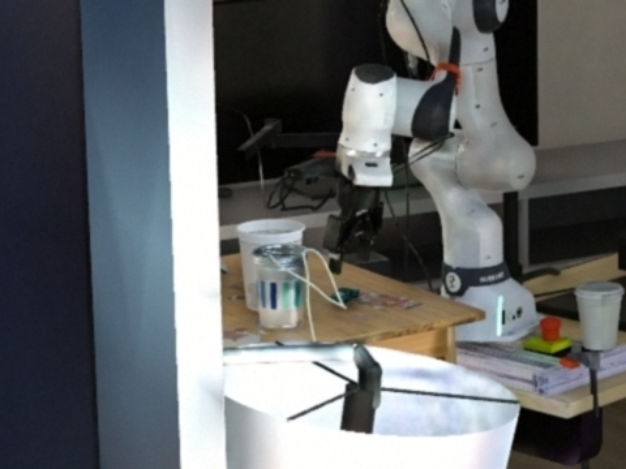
Q: How far is the emergency stop box at pixel (548, 345) from where the picture was taken in feet?
A: 16.3 feet.
Q: Can you tell how far the tub at pixel (596, 334) is from the camera in feet?
A: 16.2 feet.
Q: From where this photo was taken, how far away is the point at (519, 265) in feet?
A: 18.1 feet.
